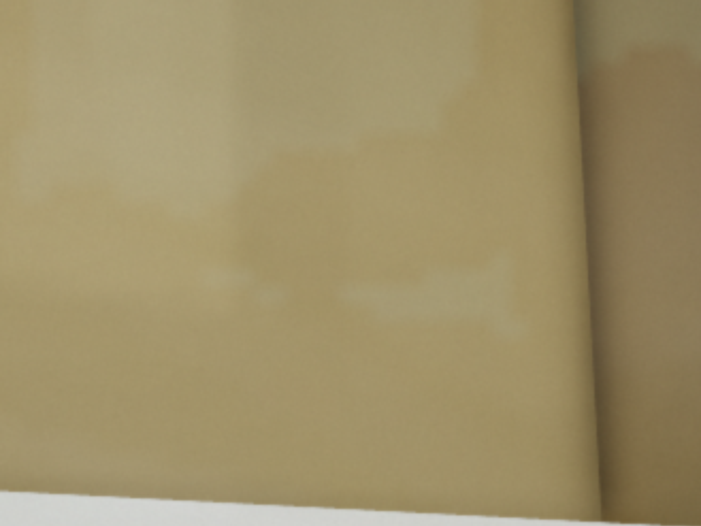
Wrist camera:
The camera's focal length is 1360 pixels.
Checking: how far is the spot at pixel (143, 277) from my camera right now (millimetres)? 223mm
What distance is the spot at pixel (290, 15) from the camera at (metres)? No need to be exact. 0.25m
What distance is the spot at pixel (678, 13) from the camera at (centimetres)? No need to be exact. 27cm
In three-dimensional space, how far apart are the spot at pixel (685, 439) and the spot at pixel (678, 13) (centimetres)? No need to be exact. 8cm
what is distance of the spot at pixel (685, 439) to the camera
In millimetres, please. 256mm
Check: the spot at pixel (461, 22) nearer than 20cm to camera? nope
